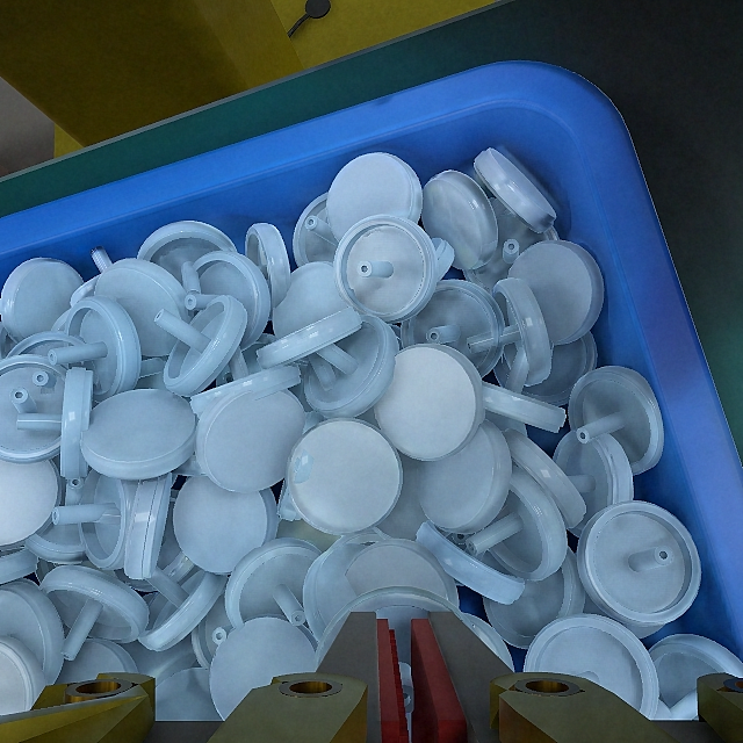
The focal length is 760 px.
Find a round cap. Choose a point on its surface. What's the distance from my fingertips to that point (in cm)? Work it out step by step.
Where the fingertips would meet: pixel (402, 684), depth ≈ 13.0 cm
Round cap: pixel (642, 585), depth ≈ 20.0 cm
Ahead = object depth - fingertip depth = 20.0 - 13.0 = 7.0 cm
Right of the fingertips ≈ 6.6 cm
Down from the fingertips ≈ 0.3 cm
Total distance = √(ahead² + right² + down²) = √(7.0² + 6.6² + 0.3²) = 9.6 cm
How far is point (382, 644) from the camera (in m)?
0.113
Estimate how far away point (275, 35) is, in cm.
60.7
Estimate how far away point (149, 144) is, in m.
0.291
